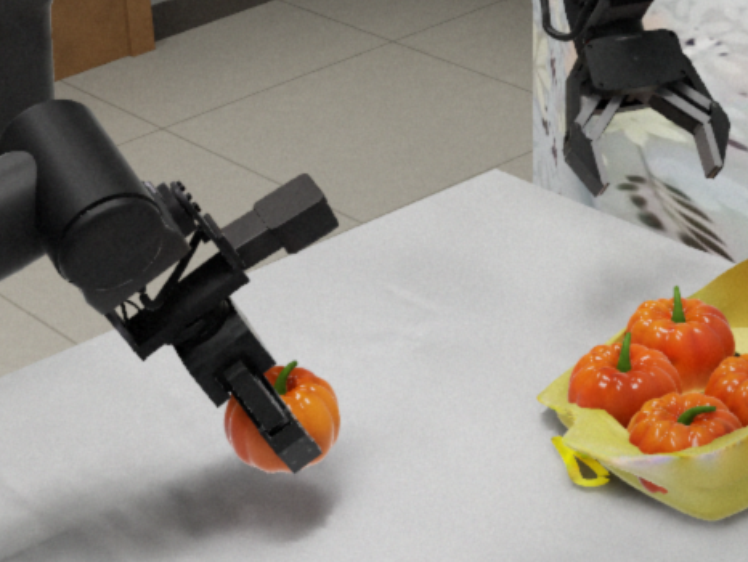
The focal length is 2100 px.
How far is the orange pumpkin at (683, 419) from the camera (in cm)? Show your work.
Physical size ≈ 7.7 cm
Opposite edges: (629, 432), (728, 409)
Size in the image = √((728 - 629)² + (432 - 409)²) = 102 px
Distance = focal length · physical size / size in the image = 2100 · 7.7 / 102 = 158.5 cm
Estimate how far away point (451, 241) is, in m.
1.968
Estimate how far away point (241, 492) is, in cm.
162.7
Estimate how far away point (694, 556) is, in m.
1.494
